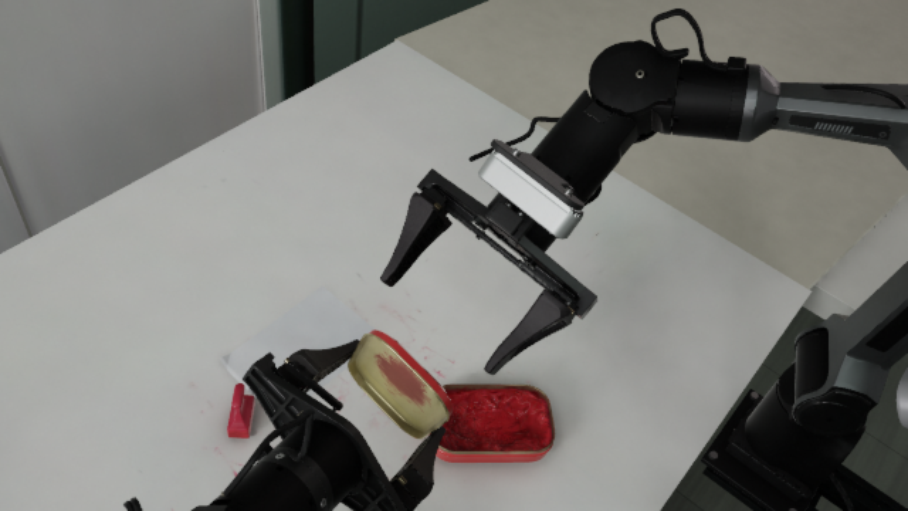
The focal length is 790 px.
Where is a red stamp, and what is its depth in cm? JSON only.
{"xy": [241, 425], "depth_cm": 79.9}
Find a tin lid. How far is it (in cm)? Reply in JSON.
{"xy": [424, 399], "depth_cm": 60.0}
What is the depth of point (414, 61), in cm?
128.5
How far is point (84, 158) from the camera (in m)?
1.48
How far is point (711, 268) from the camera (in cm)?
105.4
